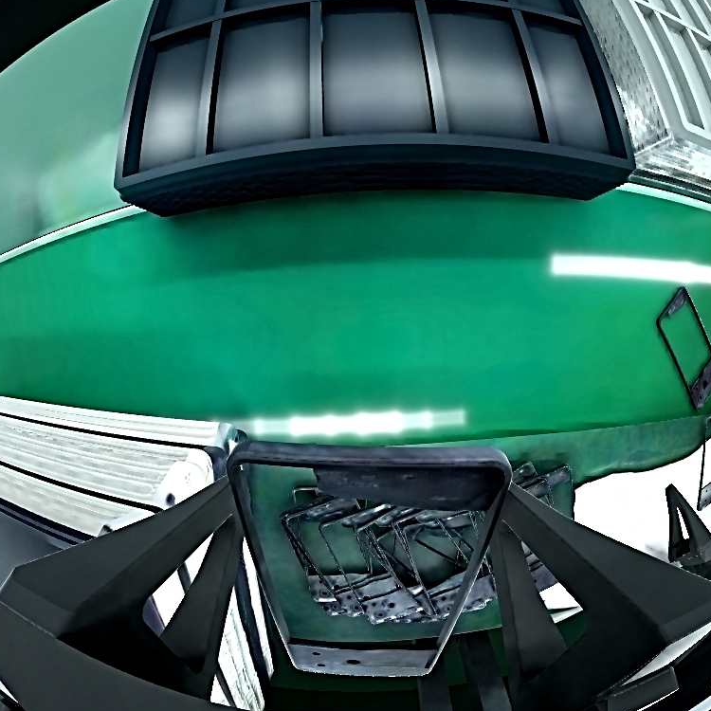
### Range to point <332, 414>?
a. 8 centimetres
b. 37 centimetres
c. 18 centimetres
d. 78 centimetres
b

### Of point <240, 167> and point <97, 365>, which has the smaller depth?
a. point <240, 167>
b. point <97, 365>
a

### I'd like to know which is nearer the camera: point <383, 119> or point <356, 392>.
a. point <356, 392>
b. point <383, 119>
b

### Distance of point <63, 195> from the lens?
a. 20 centimetres
b. 34 centimetres
c. 59 centimetres
d. 102 centimetres
b

